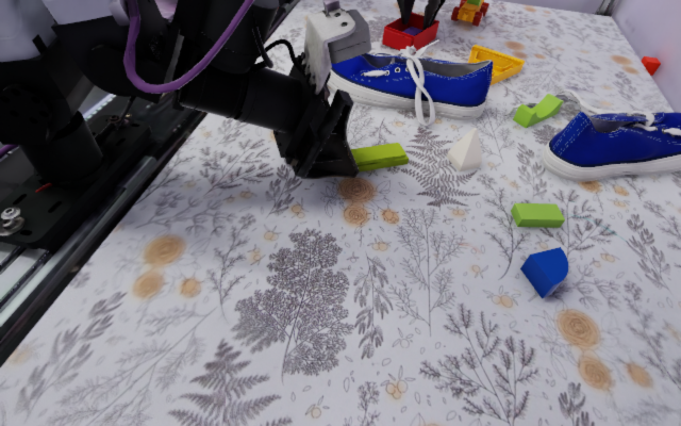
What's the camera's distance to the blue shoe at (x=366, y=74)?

Its depth is about 58.8 centimetres.

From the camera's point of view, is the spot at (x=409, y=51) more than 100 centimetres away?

no

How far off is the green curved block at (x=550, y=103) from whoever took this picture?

Estimated at 59.5 centimetres.

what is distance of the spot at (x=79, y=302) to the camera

Its depth is about 35.1 centimetres.

